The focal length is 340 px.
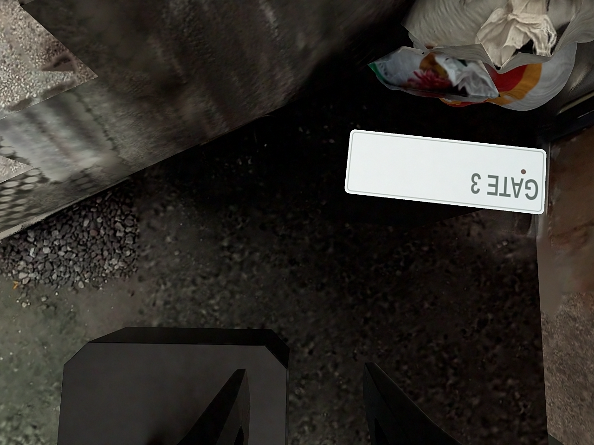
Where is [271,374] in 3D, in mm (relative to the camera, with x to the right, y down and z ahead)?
(-69, 408, 912)

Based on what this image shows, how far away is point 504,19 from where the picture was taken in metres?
0.730

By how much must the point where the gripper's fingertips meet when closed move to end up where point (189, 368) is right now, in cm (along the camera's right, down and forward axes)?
(-29.3, 34.3, 81.1)

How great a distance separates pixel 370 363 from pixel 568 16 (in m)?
0.929

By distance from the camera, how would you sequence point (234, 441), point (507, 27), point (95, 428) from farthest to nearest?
1. point (95, 428)
2. point (507, 27)
3. point (234, 441)

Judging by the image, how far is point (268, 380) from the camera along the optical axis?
910mm

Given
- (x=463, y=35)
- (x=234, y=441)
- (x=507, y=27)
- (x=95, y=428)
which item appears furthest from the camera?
(x=95, y=428)

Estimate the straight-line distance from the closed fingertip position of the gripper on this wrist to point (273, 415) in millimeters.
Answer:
922

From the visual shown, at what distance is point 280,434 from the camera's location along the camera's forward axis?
2.939 ft

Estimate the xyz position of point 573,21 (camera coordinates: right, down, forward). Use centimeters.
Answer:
(60.7, -44.1, 74.7)

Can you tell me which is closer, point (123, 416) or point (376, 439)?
point (376, 439)

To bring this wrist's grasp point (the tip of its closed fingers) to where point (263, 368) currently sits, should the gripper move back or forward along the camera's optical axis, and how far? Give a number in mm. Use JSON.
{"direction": "forward", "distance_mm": 808}

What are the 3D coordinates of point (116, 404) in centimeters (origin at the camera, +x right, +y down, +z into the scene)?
(-48.1, 48.7, 90.9)

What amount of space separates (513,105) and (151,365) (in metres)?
1.329

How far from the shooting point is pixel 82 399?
2.989 ft

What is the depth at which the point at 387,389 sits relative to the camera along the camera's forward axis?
0.278 feet

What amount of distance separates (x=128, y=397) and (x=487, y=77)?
125.0 cm

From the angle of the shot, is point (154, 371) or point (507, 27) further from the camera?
point (154, 371)

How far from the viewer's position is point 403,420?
7.1 cm

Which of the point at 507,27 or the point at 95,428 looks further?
the point at 95,428

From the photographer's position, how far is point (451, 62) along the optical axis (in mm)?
901

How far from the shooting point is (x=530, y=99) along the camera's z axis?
1.023 metres

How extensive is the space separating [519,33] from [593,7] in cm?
19.8

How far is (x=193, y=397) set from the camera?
908 millimetres

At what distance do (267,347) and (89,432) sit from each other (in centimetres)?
51.9

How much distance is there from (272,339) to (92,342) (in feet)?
1.616

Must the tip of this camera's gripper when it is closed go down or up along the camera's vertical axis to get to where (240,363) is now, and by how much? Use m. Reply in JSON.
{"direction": "down", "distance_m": 0.331}
